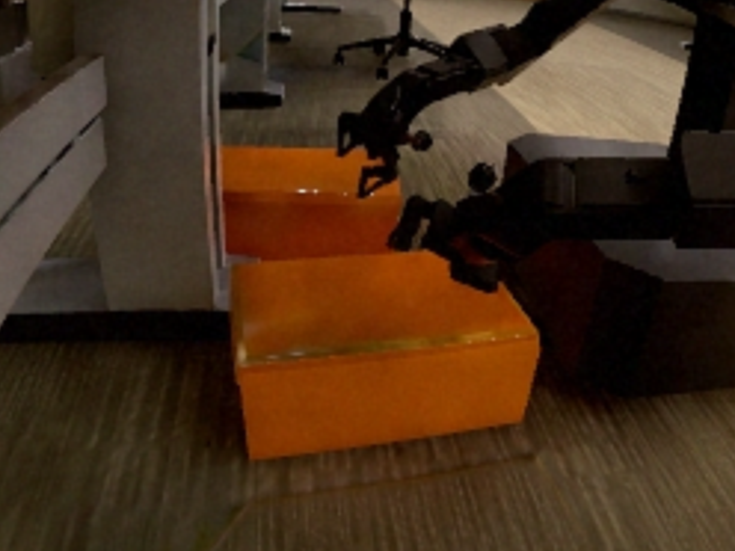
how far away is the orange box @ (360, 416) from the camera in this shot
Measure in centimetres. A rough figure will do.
83 cm
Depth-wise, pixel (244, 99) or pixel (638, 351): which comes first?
Pixel (638, 351)
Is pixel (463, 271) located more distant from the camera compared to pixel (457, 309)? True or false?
False
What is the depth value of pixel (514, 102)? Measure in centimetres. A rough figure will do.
256 cm
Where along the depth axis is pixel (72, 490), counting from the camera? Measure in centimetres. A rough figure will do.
76 cm
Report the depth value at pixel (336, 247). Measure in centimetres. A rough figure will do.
124 cm
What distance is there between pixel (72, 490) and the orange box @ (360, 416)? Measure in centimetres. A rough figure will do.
40 cm
